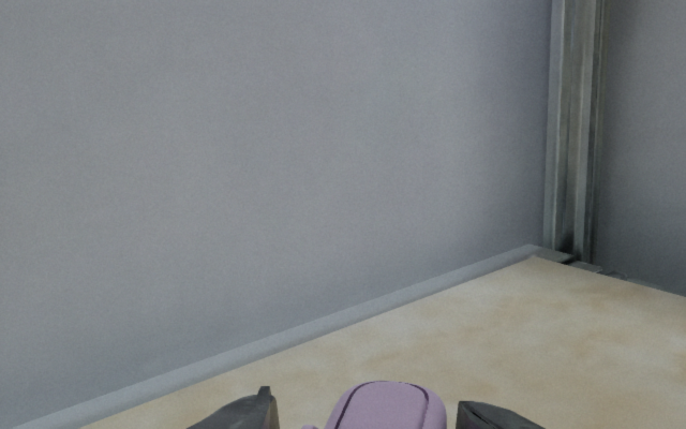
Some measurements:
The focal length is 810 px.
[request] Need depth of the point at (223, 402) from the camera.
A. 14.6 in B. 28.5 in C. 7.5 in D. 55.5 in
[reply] A.
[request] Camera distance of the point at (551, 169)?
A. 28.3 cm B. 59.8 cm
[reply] B.
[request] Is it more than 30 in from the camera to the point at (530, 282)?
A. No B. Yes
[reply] A.
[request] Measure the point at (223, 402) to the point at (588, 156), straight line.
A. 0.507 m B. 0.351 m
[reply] B.
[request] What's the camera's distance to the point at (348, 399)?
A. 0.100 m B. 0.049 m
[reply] A.
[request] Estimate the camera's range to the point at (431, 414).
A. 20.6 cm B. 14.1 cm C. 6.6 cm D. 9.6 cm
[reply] D.
